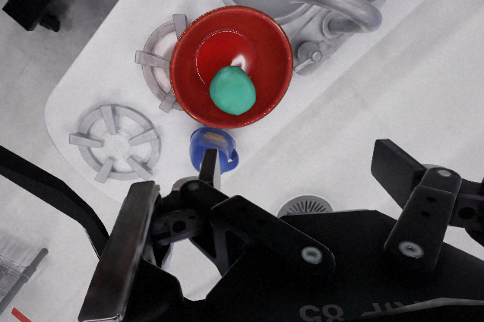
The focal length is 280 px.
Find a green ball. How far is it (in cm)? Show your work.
Pixel: (223, 86)
Endpoints: (215, 73), (250, 108)
Size in the image = √((250 - 215)² + (108 - 73)²) = 49 px
True size ≈ 6.5 cm
Depth = focal length · true size / size in the image = 280 · 6.5 / 49 = 37.1 cm
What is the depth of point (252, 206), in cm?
9.4
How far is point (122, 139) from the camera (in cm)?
45.3
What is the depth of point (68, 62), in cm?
82.2
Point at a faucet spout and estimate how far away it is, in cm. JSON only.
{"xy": [357, 6], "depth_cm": 25.1}
